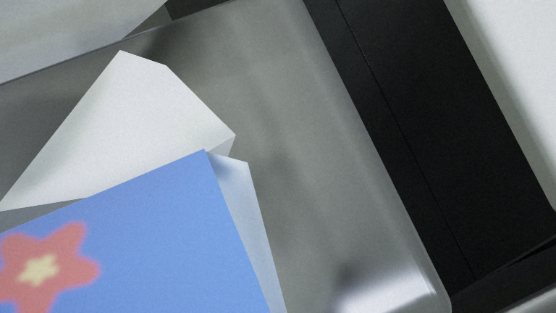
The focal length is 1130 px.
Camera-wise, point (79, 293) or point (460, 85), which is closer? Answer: Point (79, 293).
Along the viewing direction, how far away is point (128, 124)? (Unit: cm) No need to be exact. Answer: 48 cm.
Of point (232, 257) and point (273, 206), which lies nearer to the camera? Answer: Point (232, 257).
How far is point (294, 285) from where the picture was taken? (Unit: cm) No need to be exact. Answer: 52 cm.
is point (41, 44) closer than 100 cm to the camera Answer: Yes.
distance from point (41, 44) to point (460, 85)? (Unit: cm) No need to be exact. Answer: 20 cm.
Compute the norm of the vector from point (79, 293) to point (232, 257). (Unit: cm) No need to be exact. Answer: 6 cm.
